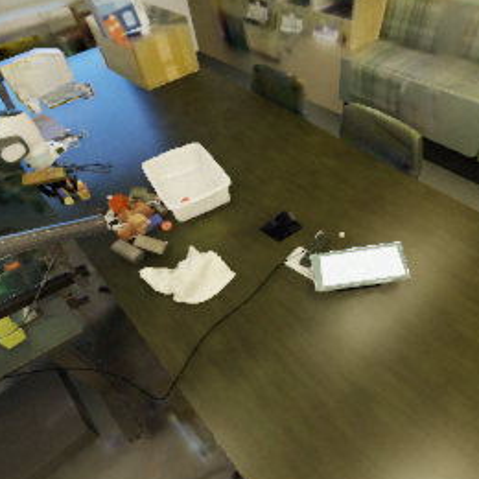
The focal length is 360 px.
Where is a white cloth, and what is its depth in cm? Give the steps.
Location: (185, 280)
Edge pixels: (160, 291), (224, 261)
Size in the image = √((224 − 160)² + (291 − 261)²) = 71 px
Real size ≈ 23.3 cm
Depth = focal length × real size ÷ size in the image = 360 × 23.3 ÷ 71 = 118.1 cm
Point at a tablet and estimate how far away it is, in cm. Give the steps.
Location: (371, 258)
Edge pixels: (313, 275), (405, 261)
Size in the image = √((405 − 313)² + (275 − 261)²) = 93 px
Real size ≈ 29.5 cm
Depth = focal length × real size ÷ size in the image = 360 × 29.5 ÷ 93 = 114.2 cm
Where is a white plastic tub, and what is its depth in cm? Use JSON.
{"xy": [177, 172], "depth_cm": 159.3}
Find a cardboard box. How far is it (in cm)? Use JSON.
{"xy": [168, 35], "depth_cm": 203.7}
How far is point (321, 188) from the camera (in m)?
1.481
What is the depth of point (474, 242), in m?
1.251
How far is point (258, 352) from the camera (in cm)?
105.0
